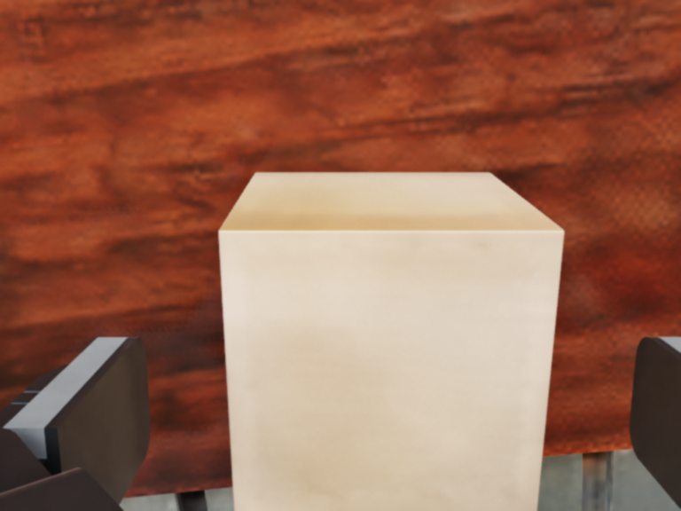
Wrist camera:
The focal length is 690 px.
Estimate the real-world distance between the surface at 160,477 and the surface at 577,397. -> 0.122 m
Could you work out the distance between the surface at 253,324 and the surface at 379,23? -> 0.083 m
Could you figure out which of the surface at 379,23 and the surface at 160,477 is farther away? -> the surface at 160,477
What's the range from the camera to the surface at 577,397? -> 0.194 m
